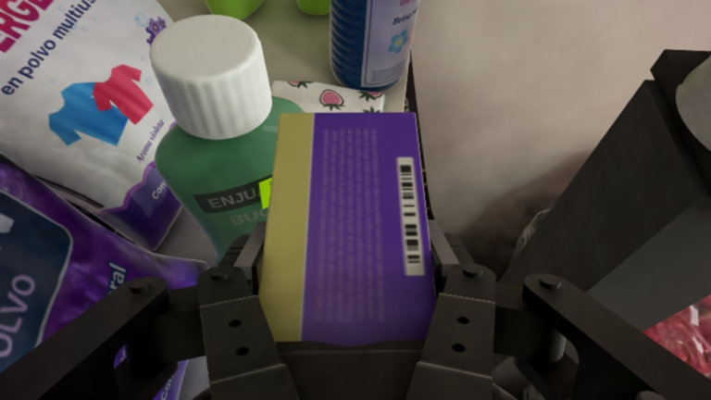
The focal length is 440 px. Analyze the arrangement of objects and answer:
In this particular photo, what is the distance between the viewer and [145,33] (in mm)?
309

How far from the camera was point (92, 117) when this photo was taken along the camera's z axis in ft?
0.888

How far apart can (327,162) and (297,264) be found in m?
0.038

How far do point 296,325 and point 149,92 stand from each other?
9.70 inches

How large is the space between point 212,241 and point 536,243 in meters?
0.556

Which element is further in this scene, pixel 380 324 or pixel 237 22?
pixel 237 22

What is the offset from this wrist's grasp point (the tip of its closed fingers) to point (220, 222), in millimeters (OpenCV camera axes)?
(-70, -6, 81)

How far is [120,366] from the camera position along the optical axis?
0.111 m

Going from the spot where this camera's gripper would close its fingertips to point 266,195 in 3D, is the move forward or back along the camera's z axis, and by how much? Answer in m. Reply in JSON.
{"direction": "forward", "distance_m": 0.070}

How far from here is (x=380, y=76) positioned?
1.287 ft

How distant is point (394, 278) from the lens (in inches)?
5.01

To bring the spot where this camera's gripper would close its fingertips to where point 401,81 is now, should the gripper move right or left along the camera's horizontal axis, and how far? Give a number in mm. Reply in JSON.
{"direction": "right", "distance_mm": 47}

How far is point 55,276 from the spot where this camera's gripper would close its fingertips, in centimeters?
13.6

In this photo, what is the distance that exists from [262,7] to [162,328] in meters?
0.451

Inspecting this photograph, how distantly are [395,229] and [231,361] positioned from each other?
0.071 m

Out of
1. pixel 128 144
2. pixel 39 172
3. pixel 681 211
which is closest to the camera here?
pixel 39 172

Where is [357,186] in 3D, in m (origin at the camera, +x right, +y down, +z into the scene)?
(0.001, -0.004, 0.145)

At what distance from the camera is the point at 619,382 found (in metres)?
0.085

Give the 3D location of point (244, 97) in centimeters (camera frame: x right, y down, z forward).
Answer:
(-4.4, -4.1, 17.6)

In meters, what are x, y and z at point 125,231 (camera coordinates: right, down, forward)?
(-0.158, 0.022, 0.305)

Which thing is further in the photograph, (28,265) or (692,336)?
(692,336)

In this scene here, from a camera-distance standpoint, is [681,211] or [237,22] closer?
[237,22]

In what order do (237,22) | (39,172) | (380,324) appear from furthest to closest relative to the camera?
(39,172) → (237,22) → (380,324)

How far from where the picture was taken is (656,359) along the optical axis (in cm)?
8.5

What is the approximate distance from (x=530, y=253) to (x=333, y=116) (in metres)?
0.623

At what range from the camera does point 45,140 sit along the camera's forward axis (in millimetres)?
248

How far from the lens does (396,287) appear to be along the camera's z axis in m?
0.126
